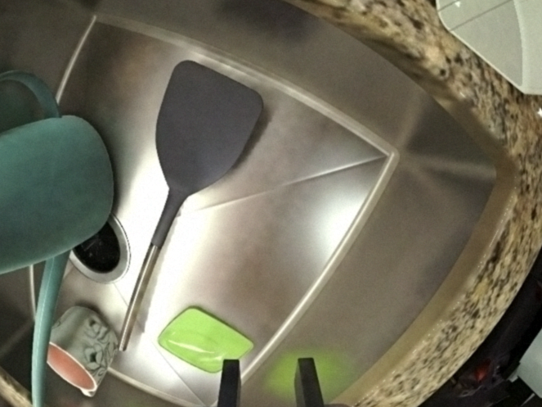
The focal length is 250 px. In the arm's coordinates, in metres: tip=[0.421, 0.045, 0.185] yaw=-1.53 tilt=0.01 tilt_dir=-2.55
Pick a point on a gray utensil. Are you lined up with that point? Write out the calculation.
Gray utensil: at (188, 126)
Going straight down, the gripper lands at: (261, 239)
Gap right in the picture ≈ -0.066 m
Gap up in the picture ≈ 0.116 m
Picture right, in the arm's axes = (cos(yaw), sin(yaw)) = (cos(-1.53), sin(-1.53)) = (0.041, -0.999)
Picture up, in the arm's axes = (-sin(yaw), cos(yaw)) = (0.999, 0.041)
Move = gap right × picture right + gap up × picture up = -0.066 × (0.041, -0.999) + 0.116 × (0.999, 0.041) = (0.113, 0.071) m
New position = tip + move = (0.421, 0.045) + (0.113, 0.071) = (0.534, 0.116) m
Distance to move = √(0.113² + 0.071²) = 0.133 m
Lined up (within 0.02 m)? 0.133 ≥ 0.02, so no
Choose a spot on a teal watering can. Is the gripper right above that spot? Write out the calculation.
Teal watering can: at (24, 219)
Going straight down, the gripper lands at: (261, 239)
Gap right in the picture ≈ -0.172 m
Gap up in the picture ≈ 0.060 m
Picture right, in the arm's axes = (cos(yaw), sin(yaw)) = (cos(-1.53), sin(-1.53)) = (0.041, -0.999)
Picture up, in the arm's axes = (-sin(yaw), cos(yaw)) = (0.999, 0.041)
Move = gap right × picture right + gap up × picture up = -0.172 × (0.041, -0.999) + 0.060 × (0.999, 0.041) = (0.053, 0.174) m
New position = tip + move = (0.421, 0.045) + (0.053, 0.174) = (0.474, 0.219) m
Distance to move = √(0.053² + 0.174²) = 0.182 m
Lined up (within 0.02 m)? 0.182 ≥ 0.02, so no
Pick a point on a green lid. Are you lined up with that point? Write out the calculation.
Green lid: at (219, 342)
Going straight down, the gripper lands at: (261, 239)
Gap right in the picture ≈ -0.055 m
Gap up in the picture ≈ -0.151 m
Picture right, in the arm's axes = (cos(yaw), sin(yaw)) = (cos(-1.53), sin(-1.53)) = (0.041, -0.999)
Picture up, in the arm's axes = (-sin(yaw), cos(yaw)) = (0.999, 0.041)
Move = gap right × picture right + gap up × picture up = -0.055 × (0.041, -0.999) + (-0.151) × (0.999, 0.041) = (-0.153, 0.049) m
New position = tip + move = (0.421, 0.045) + (-0.153, 0.049) = (0.268, 0.094) m
Distance to move = √((-0.153)² + 0.049²) = 0.161 m
Lined up (within 0.02 m)? 0.161 ≥ 0.02, so no
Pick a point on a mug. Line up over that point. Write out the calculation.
Mug: at (96, 341)
Going straight down, the gripper lands at: (261, 239)
Gap right in the picture ≈ -0.219 m
Gap up in the picture ≈ -0.136 m
Picture right, in the arm's axes = (cos(yaw), sin(yaw)) = (cos(-1.53), sin(-1.53)) = (0.041, -0.999)
Picture up, in the arm's axes = (-sin(yaw), cos(yaw)) = (0.999, 0.041)
Move = gap right × picture right + gap up × picture up = -0.219 × (0.041, -0.999) + (-0.136) × (0.999, 0.041) = (-0.145, 0.213) m
New position = tip + move = (0.421, 0.045) + (-0.145, 0.213) = (0.276, 0.258) m
Distance to move = √((-0.145)² + 0.213²) = 0.258 m
Lined up already (within 0.02 m)? 0.258 ≥ 0.02, so no
